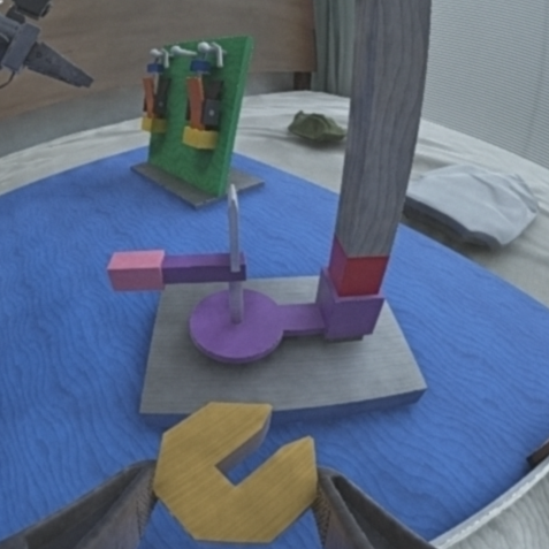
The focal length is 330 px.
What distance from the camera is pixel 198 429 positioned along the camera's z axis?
87 mm

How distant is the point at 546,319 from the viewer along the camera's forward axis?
223mm

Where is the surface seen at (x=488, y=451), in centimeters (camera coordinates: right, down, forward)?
(12.5, 10.1, 14.2)

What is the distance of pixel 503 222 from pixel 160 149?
0.458 metres

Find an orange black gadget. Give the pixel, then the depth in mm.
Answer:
(197,116), 307 mm

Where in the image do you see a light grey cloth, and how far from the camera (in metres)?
(496, 201), 0.383 metres

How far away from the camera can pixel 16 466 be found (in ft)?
0.377

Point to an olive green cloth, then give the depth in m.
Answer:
(317,128), 0.558 m

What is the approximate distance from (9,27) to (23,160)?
47.3 centimetres

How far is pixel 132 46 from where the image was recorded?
734 mm

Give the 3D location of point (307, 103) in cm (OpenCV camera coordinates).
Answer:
(12.5, -57.6, 100.1)

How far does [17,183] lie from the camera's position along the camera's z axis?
1.518 ft

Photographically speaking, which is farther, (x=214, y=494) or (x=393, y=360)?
(x=393, y=360)

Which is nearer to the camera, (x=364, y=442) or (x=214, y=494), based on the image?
(x=214, y=494)

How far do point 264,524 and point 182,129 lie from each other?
40.0 centimetres

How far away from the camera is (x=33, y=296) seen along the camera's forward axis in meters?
0.218

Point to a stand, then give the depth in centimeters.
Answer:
(203,314), 17.7 centimeters

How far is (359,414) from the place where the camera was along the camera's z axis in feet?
0.543

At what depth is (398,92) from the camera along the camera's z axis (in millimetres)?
100

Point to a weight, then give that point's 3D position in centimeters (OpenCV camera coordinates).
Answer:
(223, 524), at (-1.1, 6.2, 6.4)

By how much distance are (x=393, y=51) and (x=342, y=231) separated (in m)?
0.082

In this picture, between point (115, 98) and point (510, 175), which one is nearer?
point (510, 175)
